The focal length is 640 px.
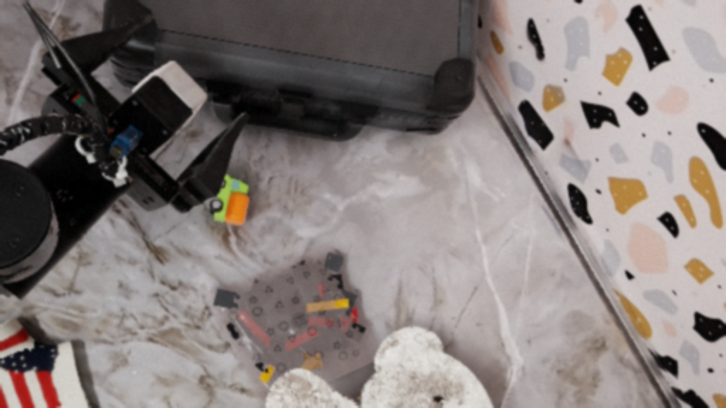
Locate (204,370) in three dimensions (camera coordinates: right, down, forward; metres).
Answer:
(-0.145, 0.152, 0.581)

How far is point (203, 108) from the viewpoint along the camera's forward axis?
2.078 feet

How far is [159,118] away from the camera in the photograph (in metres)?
0.35

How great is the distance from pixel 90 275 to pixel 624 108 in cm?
51.4

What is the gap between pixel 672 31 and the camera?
50.6cm

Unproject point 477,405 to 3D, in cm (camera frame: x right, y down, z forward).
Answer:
(9.9, 17.6, 55.4)

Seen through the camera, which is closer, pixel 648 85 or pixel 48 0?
pixel 648 85

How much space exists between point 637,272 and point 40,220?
58.0cm

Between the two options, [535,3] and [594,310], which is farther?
[594,310]

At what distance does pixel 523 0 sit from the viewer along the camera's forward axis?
2.096 feet

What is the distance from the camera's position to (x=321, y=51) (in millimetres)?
566

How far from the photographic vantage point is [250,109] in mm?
621

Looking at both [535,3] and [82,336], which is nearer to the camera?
[82,336]

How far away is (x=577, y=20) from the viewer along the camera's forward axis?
0.59 m

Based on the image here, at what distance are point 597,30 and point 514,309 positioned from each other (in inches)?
11.29

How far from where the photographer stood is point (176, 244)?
1.967 feet

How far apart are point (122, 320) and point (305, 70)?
0.28m
